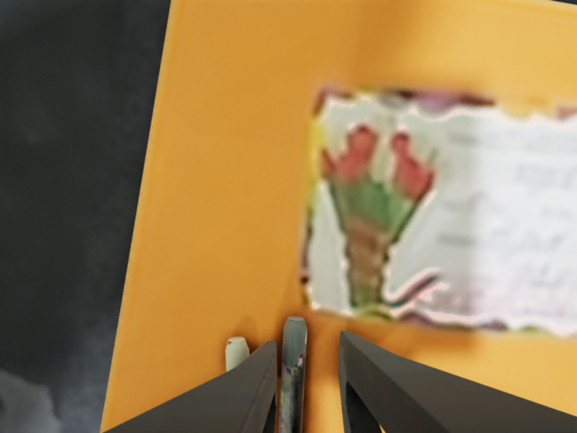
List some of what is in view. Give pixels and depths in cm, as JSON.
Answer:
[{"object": "dark writing utensil", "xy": [295, 416], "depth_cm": 12.1}]

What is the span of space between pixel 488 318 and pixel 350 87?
0.075 m

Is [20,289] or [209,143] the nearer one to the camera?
[209,143]

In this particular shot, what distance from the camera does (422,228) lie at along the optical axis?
12.4 cm

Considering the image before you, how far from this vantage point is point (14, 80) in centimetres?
18.1

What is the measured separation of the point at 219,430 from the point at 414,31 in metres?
0.110

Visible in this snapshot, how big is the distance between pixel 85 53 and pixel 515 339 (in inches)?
7.34

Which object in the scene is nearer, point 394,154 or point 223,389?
point 223,389

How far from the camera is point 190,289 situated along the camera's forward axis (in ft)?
0.412

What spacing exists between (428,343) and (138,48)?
155 millimetres

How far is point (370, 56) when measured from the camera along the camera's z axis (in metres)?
0.122

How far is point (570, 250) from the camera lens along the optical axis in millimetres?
124

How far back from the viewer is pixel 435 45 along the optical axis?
122 mm

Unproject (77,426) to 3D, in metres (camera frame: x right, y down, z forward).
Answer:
(-0.090, 0.089, 0.189)

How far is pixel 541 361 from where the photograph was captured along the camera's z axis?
0.126 m

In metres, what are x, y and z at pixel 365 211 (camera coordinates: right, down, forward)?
(0.021, -0.001, 0.124)

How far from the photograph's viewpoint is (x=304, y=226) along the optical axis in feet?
0.408
